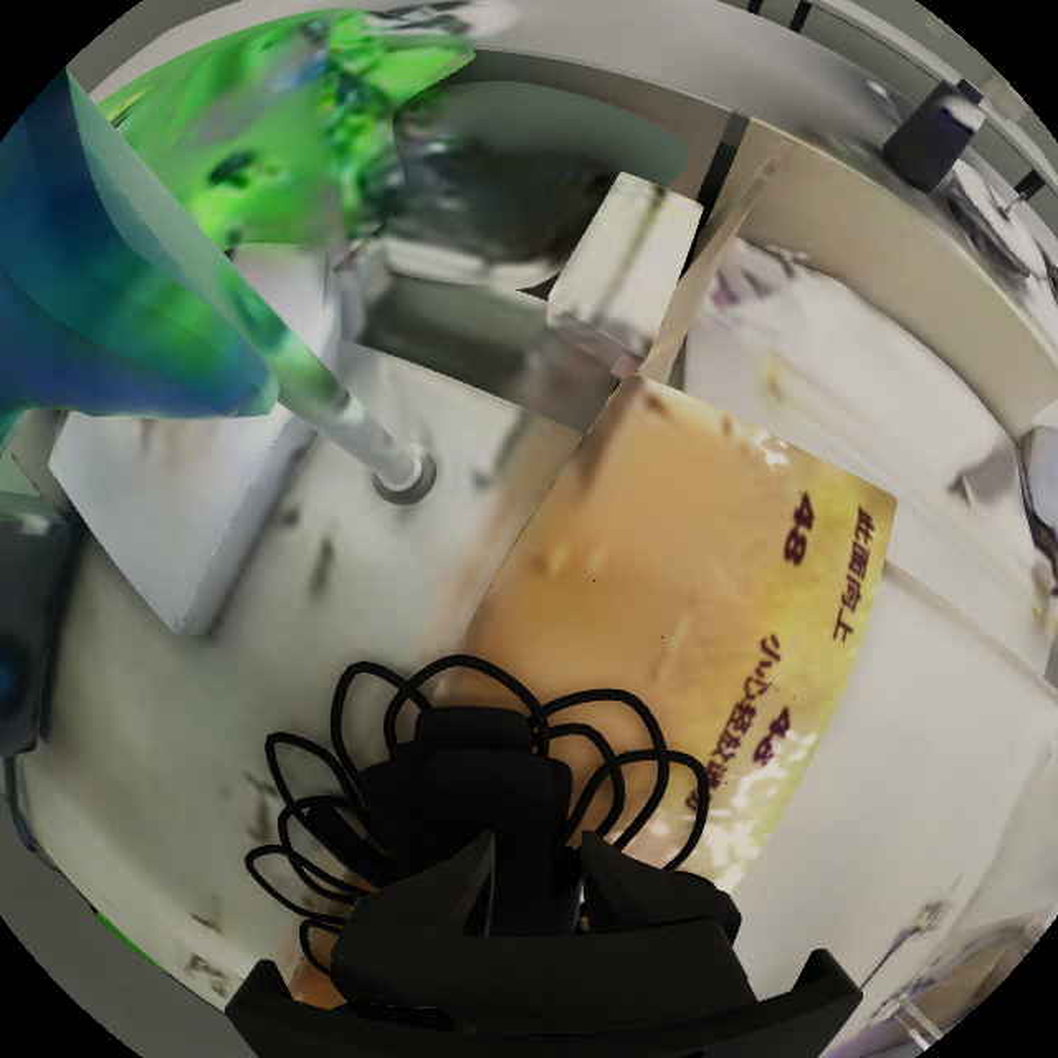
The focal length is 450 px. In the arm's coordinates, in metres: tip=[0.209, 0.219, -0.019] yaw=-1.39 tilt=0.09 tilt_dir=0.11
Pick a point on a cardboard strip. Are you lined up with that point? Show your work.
Cardboard strip: pixel (655, 600)
Spot straight below the gripper: (537, 837)
Offset right in the picture ~ 0.051 m
Offset up in the picture ~ 0.084 m
Picture right, in the arm's axes = (cos(yaw), sin(yaw)) = (cos(-1.39), sin(-1.39)) = (0.180, -0.984)
Picture up, in the arm's axes = (-sin(yaw), cos(yaw)) = (0.984, 0.180)
Move = offset right * picture right + offset up * picture up = 0.051 * (0.180, -0.984) + 0.084 * (0.984, 0.180) = (0.092, -0.035) m
Goal = tip + move = (0.209, 0.219) + (0.092, -0.035) = (0.301, 0.184) m
Length of the move = sqrt(0.092**2 + (-0.035)**2) = 0.098 m
Lined up (within 0.02 m)? 0.098 >= 0.02, so no
